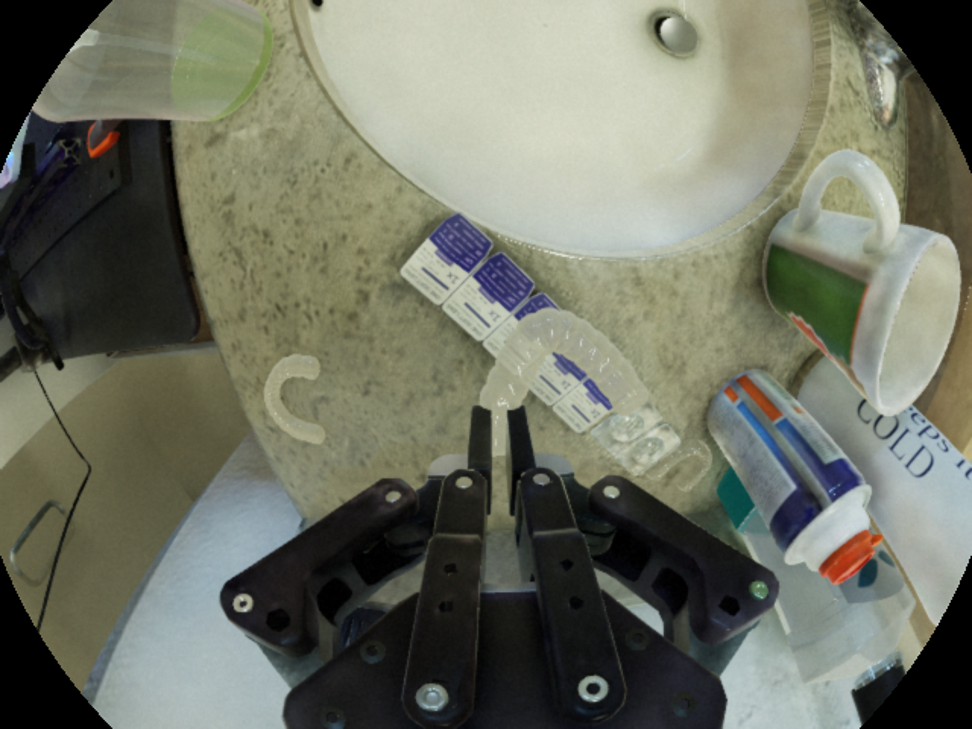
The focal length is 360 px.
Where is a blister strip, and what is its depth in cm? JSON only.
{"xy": [468, 248], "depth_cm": 17.3}
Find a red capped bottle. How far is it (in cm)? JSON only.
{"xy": [817, 500], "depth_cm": 11.3}
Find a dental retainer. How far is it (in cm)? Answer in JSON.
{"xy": [582, 345], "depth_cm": 12.3}
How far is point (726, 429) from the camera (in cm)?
19.6
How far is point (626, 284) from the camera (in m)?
0.184
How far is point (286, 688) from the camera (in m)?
0.163
